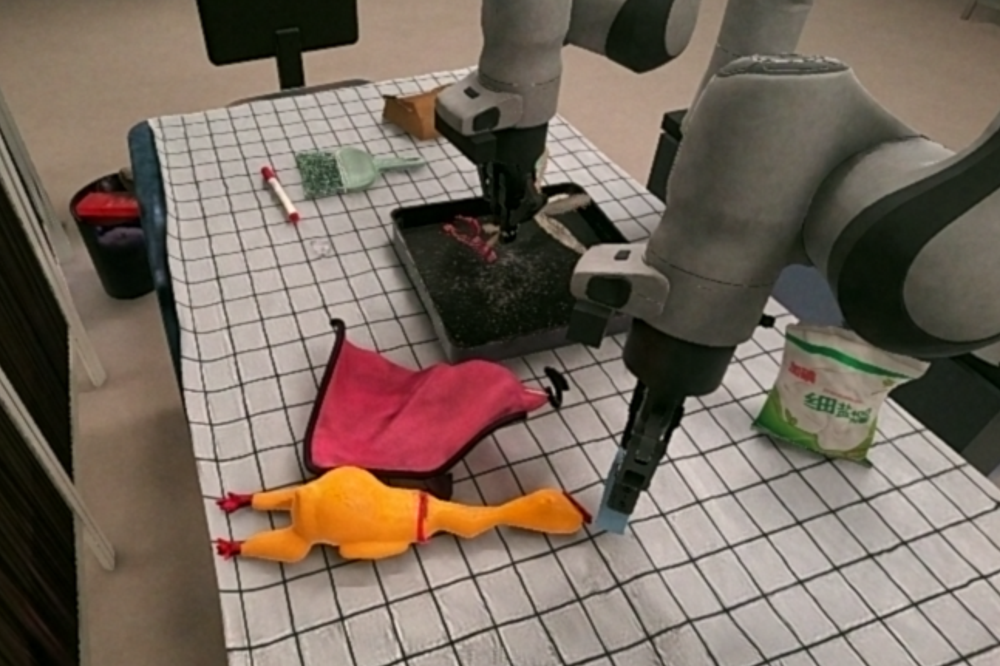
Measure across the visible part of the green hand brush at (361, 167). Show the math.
True size ≈ 19.4 cm
Edges: (300, 176), (426, 159)
Size in the image = √((426 - 300)² + (176 - 159)²) = 127 px
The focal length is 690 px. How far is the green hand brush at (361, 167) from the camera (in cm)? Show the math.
Depth = focal length × true size / size in the image = 690 × 19.4 / 127 = 105.4 cm
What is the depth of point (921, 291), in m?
0.338
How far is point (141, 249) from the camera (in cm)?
173.3
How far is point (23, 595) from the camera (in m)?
0.854
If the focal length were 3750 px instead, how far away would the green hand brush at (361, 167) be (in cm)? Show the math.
Depth = focal length × true size / size in the image = 3750 × 19.4 / 127 = 572.8 cm
